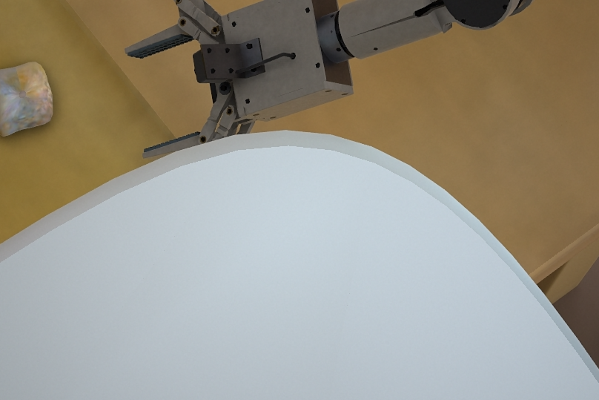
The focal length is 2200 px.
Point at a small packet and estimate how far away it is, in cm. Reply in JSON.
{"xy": [25, 108], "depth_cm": 178.5}
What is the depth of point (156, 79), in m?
1.87
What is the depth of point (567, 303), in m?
2.60
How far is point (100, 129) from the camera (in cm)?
180.0
